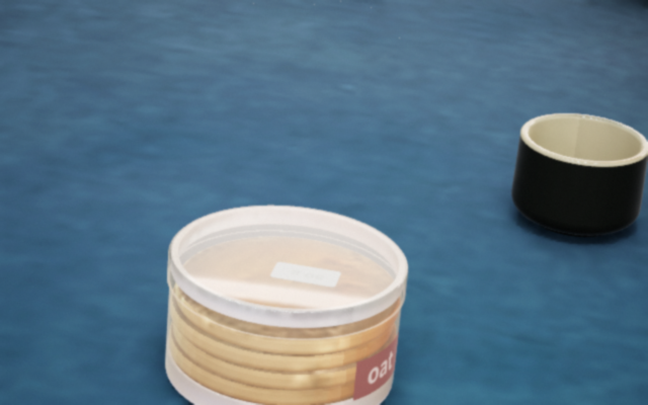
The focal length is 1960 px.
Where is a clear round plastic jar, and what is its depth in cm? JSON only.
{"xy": [273, 275], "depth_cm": 70.5}
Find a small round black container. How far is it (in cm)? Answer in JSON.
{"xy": [593, 169], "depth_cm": 85.0}
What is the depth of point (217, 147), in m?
0.932
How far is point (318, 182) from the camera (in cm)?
90.5
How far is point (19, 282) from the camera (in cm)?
79.0
